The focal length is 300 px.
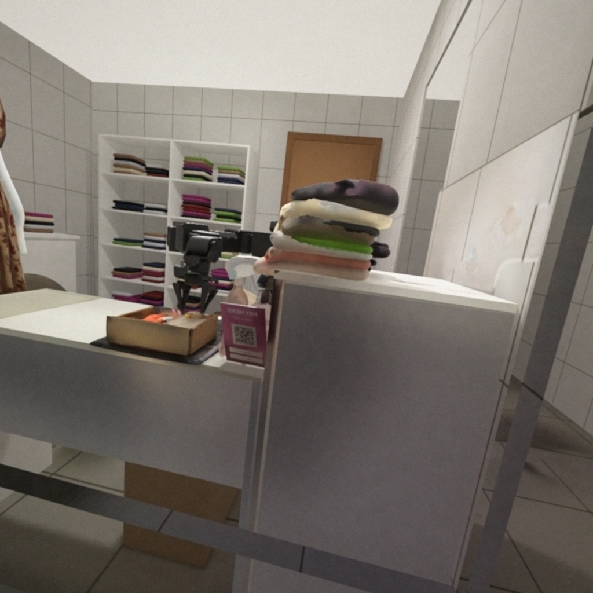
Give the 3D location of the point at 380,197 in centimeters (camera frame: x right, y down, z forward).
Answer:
(16.5, -19.5, 59.6)

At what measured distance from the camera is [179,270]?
73.0 centimetres

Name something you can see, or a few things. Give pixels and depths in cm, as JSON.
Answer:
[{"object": "black bag", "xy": [200, 357], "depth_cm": 70.9}, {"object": "brown cardboard box", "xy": [201, 335], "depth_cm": 74.9}, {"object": "magenta payment sign", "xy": [236, 335], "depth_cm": 67.6}, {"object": "white garment", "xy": [294, 246], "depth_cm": 63.7}]

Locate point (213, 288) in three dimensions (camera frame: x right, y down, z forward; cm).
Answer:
(-22.5, -2.1, 81.7)

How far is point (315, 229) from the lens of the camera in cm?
62.2

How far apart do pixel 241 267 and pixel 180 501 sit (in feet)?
2.559

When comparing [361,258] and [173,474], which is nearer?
[361,258]

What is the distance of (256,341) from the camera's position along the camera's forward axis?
674mm

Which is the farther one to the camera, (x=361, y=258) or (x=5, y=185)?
(x=5, y=185)

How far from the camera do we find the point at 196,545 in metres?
0.969

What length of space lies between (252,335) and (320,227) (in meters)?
0.274

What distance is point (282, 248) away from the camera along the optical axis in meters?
0.642

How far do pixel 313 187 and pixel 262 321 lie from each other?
0.298 metres

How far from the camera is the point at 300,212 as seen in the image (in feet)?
2.160

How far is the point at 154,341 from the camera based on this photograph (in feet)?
2.321

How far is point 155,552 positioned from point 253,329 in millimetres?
925

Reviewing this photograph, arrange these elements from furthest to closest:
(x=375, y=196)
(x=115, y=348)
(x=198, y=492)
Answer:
(x=198, y=492), (x=115, y=348), (x=375, y=196)

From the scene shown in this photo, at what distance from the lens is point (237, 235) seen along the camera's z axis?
1341 mm
